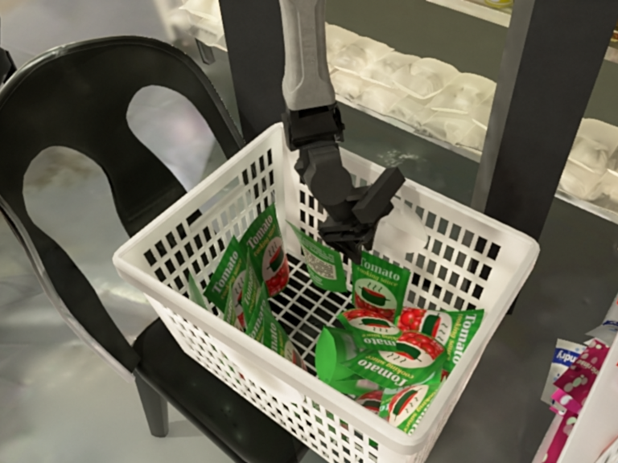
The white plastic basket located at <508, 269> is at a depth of 79.4cm.
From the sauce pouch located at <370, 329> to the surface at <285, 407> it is 18.5cm.
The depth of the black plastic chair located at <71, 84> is 90.1cm.
